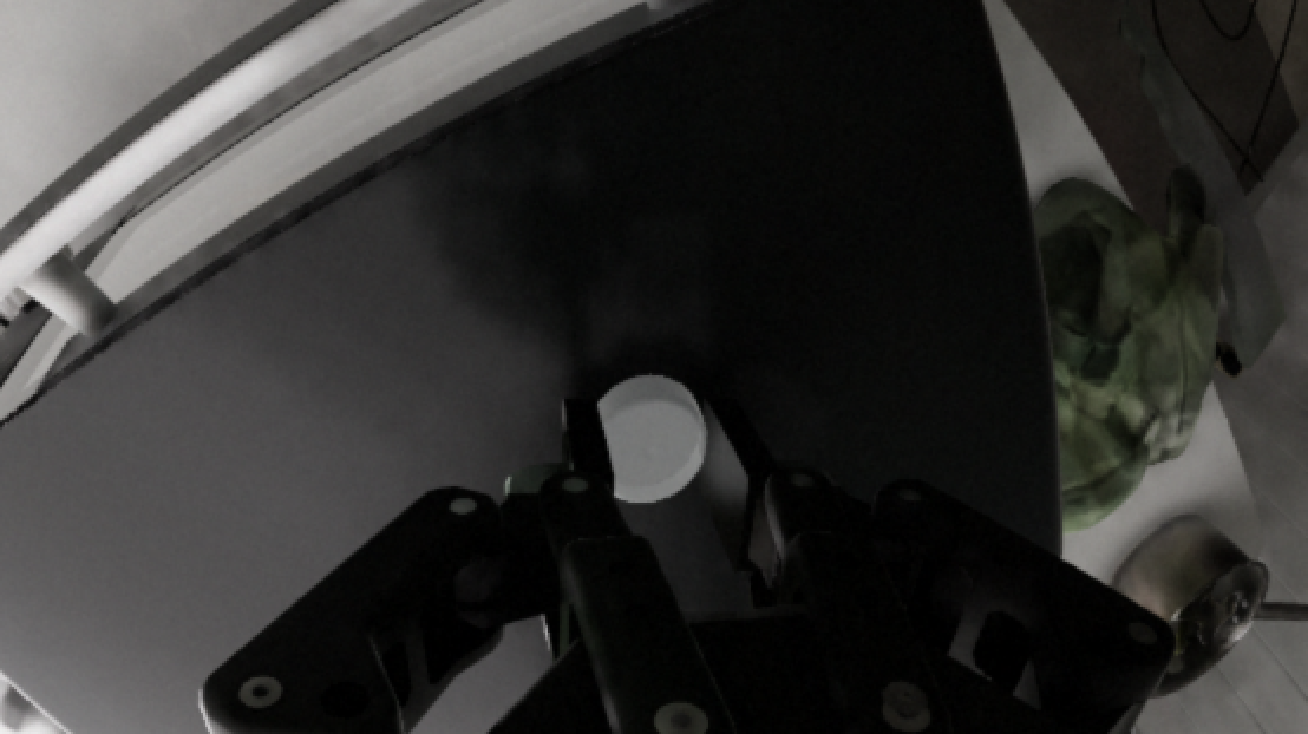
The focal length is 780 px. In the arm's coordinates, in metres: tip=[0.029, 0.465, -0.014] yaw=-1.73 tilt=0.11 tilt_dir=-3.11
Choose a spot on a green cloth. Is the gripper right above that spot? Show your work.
Green cloth: at (1101, 341)
Spot straight below the gripper: (640, 419)
Gap right in the picture: about 0.315 m
Gap up in the picture: about -0.054 m, ignoring height (the point only appears above the landing spot because of the viewpoint)
Picture right, in the arm's axes = (cos(yaw), sin(yaw)) = (cos(-1.73), sin(-1.73)) = (-0.159, -0.987)
Picture up, in the arm's axes = (-sin(yaw), cos(yaw)) = (0.987, -0.159)
Move = gap right * picture right + gap up * picture up = 0.315 * (-0.159, -0.987) + (-0.054) * (0.987, -0.159) = (-0.103, -0.302) m
Goal = tip + move = (0.029, 0.465) + (-0.103, -0.302) = (-0.074, 0.163) m
Length of the move = sqrt((-0.103)^2 + (-0.302)^2) = 0.319 m
Lined up (within 0.02 m)? 0.319 >= 0.02, so no
